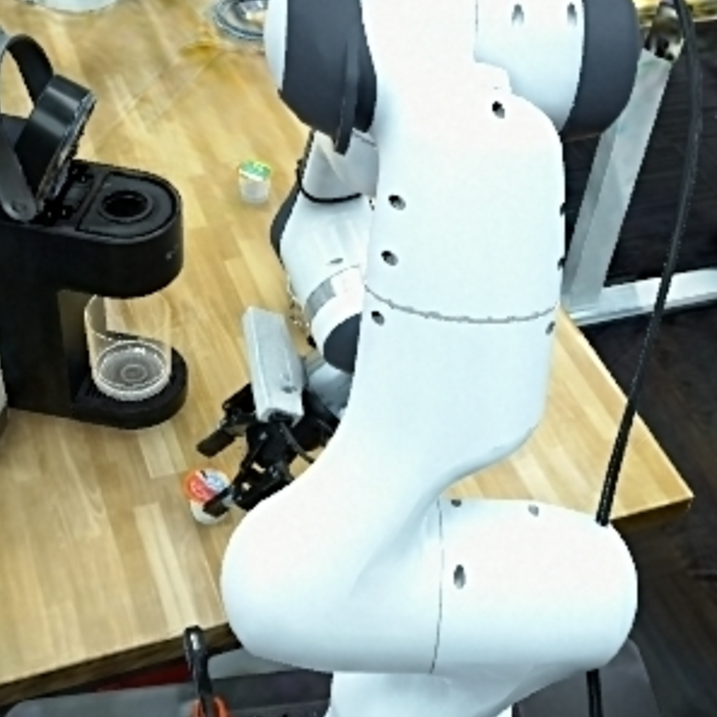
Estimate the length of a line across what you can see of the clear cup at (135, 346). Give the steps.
Actual span: about 8.6 cm
Opposite edges: (89, 350), (171, 344)
Span in pixels = sqrt((171 - 89)^2 + (350 - 344)^2) = 82 px
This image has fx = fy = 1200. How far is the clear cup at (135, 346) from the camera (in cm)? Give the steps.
Depth = focal length * actual span / span in pixels = 1200 * 8.6 / 82 = 125.9 cm
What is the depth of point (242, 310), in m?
1.495
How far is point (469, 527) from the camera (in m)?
0.715
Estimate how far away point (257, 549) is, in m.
0.699
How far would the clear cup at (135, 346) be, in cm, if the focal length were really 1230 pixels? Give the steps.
Depth = focal length * actual span / span in pixels = 1230 * 8.6 / 82 = 129.0 cm
